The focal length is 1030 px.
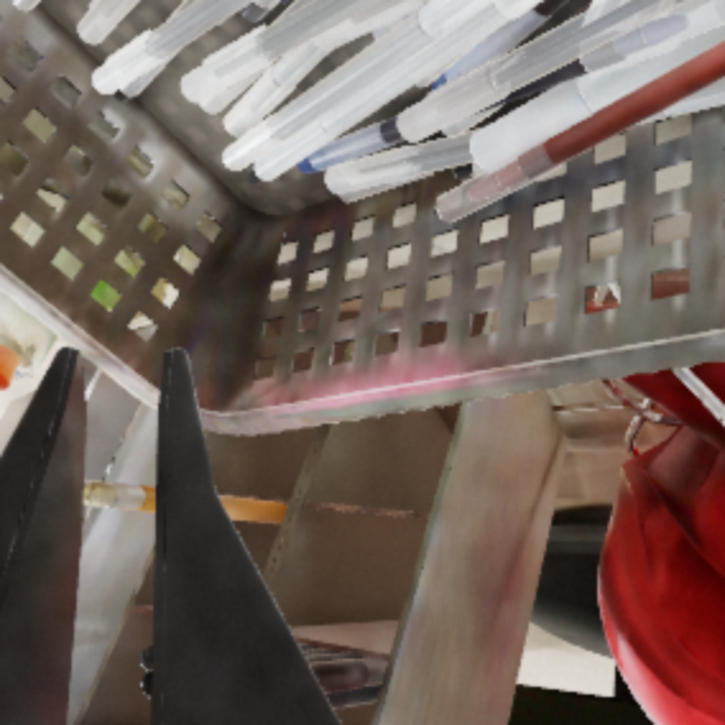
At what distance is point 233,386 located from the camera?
1.089 ft

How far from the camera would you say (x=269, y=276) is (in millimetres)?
342

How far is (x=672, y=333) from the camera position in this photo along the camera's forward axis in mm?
234

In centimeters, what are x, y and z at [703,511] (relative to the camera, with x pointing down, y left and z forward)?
(4.3, -9.9, 32.1)

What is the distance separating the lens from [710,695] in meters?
0.316

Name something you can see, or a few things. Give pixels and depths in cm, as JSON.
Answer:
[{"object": "translucent pen", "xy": [111, 80], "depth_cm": 28.7}]

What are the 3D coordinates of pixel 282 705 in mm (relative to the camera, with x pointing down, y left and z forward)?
(32, 8, 99)

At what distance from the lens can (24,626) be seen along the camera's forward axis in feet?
0.375

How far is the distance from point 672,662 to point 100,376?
248 mm

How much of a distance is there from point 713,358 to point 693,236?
2.8 cm

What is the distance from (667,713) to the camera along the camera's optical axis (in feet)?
1.160

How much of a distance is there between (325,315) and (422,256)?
0.038m

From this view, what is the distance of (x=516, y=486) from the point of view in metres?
0.371

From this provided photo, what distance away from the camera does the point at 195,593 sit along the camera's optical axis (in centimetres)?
10.8
